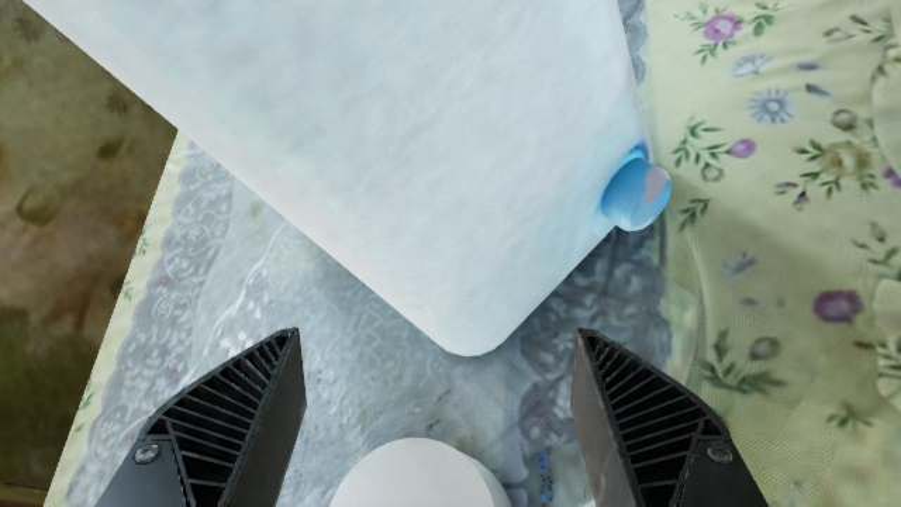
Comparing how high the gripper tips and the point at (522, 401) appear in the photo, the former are higher.
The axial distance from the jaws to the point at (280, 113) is 4 centimetres.
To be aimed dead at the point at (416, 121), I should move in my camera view up.
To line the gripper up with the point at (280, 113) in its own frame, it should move 5 centimetres left and 6 centimetres up.
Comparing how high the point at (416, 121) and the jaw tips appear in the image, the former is higher.
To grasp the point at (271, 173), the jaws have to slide left.
